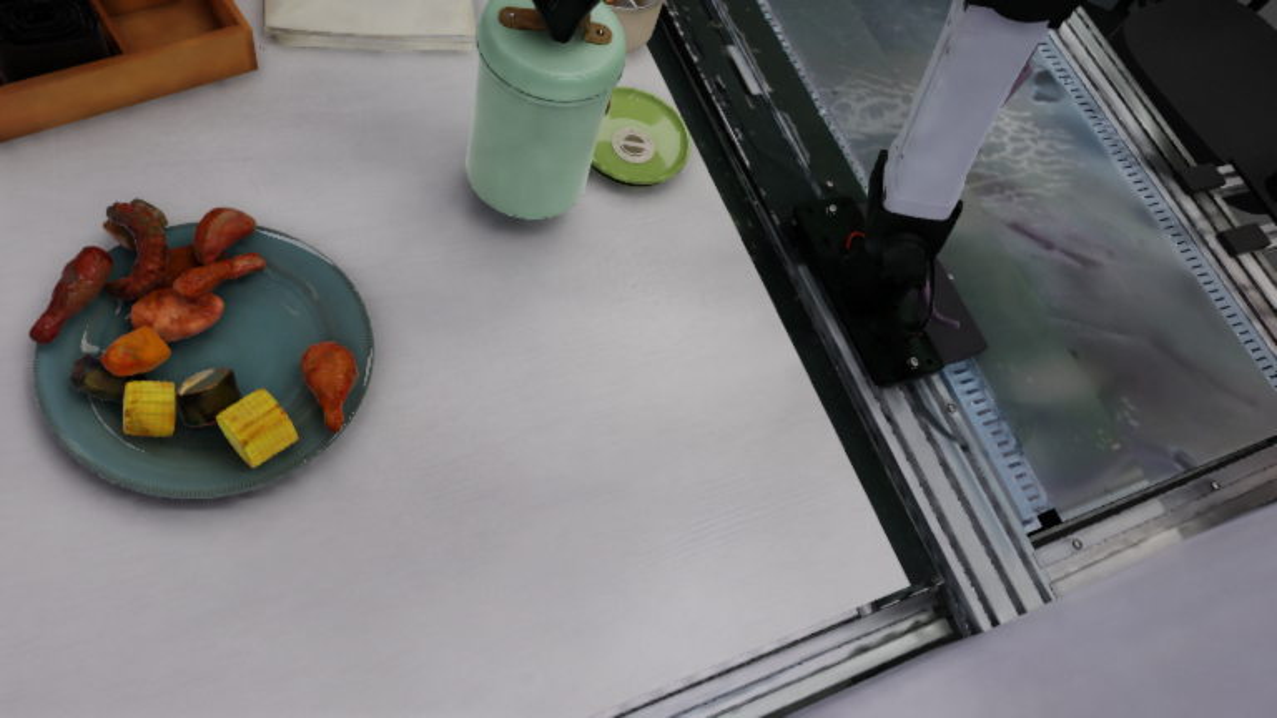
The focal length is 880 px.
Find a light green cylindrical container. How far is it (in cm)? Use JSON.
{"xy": [527, 181], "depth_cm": 71.4}
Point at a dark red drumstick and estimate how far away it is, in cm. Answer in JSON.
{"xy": [75, 273], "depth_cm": 62.5}
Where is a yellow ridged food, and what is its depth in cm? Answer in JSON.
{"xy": [258, 434], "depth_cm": 59.5}
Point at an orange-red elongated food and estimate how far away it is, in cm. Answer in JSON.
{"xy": [188, 283], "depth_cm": 64.3}
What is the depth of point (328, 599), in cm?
61.1
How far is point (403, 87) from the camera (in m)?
0.828
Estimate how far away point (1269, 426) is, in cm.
91.2
